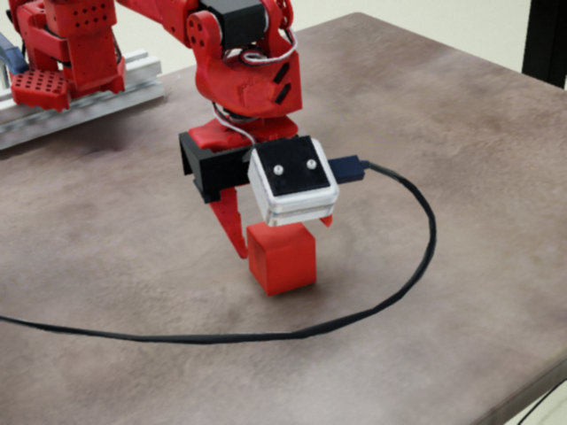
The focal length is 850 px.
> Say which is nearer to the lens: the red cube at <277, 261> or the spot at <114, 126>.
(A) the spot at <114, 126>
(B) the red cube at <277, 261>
(B) the red cube at <277, 261>
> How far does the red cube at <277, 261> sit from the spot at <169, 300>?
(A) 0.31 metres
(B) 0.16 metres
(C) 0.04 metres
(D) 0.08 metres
(D) 0.08 metres
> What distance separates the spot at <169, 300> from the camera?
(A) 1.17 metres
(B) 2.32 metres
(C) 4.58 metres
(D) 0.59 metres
(D) 0.59 metres
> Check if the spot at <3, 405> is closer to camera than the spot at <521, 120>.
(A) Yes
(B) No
(A) Yes
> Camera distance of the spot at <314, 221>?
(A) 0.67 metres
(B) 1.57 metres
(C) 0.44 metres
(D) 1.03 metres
(A) 0.67 metres
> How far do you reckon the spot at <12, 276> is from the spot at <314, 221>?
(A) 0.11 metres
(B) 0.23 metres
(B) 0.23 metres
